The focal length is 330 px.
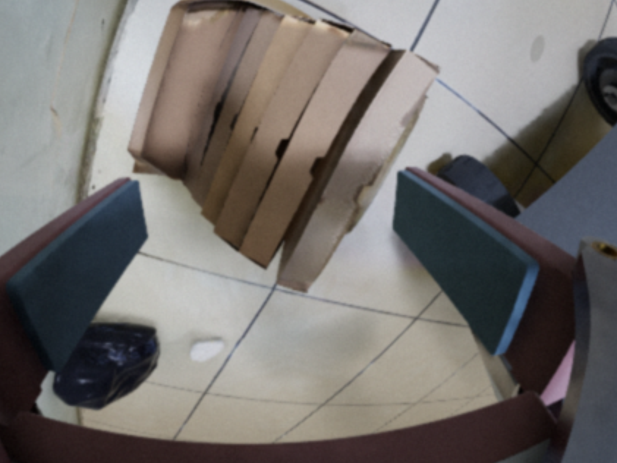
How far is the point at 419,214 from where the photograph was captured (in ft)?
0.28

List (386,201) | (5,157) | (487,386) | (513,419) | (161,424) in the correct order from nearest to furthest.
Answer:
(513,419) < (5,157) < (386,201) < (161,424) < (487,386)

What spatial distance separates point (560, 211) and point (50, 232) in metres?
0.34

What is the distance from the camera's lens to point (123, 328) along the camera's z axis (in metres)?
0.50

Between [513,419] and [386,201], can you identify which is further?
[386,201]

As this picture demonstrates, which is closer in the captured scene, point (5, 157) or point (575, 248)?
point (5, 157)

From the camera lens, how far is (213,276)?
1.654 feet

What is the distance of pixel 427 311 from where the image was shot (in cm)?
68.3

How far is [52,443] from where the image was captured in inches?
0.63

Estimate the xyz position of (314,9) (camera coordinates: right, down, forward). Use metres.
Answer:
(0.013, -0.245, 0.310)

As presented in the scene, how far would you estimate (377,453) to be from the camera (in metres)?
0.02

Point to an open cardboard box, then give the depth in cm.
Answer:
(279, 216), 22.7 cm

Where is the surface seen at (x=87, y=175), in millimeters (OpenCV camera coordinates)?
(-288, -73, 360)

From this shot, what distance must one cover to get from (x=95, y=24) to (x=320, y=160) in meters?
0.24

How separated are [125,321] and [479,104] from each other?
699 millimetres

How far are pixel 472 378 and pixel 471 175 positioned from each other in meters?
1.01

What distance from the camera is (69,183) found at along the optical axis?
1.012ft

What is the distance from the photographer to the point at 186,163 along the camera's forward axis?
30.4 centimetres
